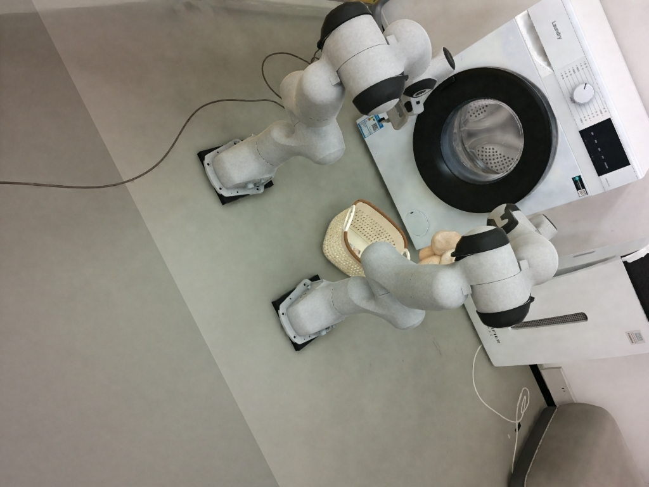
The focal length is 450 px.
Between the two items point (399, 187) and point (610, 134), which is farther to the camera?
point (399, 187)

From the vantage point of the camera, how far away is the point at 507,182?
148.9 cm

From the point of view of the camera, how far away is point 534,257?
932mm

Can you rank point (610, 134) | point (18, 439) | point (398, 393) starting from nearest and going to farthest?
point (18, 439), point (610, 134), point (398, 393)

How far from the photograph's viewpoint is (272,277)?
1402 mm

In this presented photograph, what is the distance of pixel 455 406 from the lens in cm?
182.0

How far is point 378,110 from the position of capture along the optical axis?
34.48 inches

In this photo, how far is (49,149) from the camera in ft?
3.54

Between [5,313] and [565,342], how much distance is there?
183.3 centimetres

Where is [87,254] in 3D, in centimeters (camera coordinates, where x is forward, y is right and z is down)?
(107.1, -56.9, 2.7)

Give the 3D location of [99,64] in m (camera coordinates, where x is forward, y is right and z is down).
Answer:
(1.217, -0.613, -0.486)

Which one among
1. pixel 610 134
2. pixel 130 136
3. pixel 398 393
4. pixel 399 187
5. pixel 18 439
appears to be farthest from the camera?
pixel 399 187

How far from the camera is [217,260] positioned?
129.3cm

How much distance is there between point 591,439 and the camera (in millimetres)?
1881

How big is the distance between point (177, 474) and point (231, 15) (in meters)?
1.46

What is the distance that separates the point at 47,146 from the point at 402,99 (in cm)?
95.3

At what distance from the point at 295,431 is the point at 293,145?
82.1cm

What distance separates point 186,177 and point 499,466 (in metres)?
1.73

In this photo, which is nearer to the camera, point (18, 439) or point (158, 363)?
point (18, 439)

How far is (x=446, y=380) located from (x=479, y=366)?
26.5 centimetres

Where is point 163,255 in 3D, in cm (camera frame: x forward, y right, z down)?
(119.2, -43.0, 3.3)

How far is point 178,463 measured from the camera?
1080 millimetres

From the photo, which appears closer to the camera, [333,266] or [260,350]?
[260,350]
